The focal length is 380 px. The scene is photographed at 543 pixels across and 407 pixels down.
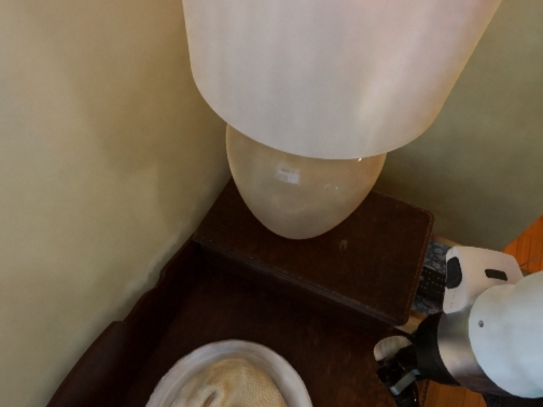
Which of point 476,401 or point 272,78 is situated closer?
point 272,78

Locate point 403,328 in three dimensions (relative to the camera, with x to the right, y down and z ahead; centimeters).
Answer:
(23.7, 22.6, 65.8)

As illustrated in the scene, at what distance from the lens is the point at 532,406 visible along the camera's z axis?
0.31m

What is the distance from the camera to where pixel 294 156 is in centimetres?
46.0

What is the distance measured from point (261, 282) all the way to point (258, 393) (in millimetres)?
198

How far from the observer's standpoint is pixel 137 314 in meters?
0.58

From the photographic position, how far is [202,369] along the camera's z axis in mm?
620

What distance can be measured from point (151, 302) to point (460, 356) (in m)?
0.46

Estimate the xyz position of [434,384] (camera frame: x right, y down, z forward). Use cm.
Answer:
(63.3, 70.5, 140.2)

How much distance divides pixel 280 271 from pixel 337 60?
0.41 metres

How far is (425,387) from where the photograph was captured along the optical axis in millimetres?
627

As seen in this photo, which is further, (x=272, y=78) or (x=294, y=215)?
(x=294, y=215)

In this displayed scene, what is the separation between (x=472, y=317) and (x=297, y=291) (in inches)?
15.74

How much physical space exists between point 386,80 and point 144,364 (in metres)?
0.59

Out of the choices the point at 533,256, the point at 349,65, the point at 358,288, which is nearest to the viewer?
the point at 349,65

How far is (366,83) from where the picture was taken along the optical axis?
0.29 metres

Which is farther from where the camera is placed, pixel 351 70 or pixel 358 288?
pixel 358 288

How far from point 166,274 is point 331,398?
0.34 m

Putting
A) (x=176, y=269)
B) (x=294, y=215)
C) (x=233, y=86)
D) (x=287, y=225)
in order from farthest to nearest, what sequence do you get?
(x=176, y=269), (x=287, y=225), (x=294, y=215), (x=233, y=86)

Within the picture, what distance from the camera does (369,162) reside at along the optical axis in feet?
1.57

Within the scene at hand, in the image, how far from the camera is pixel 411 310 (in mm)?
589

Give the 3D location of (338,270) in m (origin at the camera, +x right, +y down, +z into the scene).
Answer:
(0.112, 0.113, 0.621)

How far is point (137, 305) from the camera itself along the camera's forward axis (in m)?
0.58
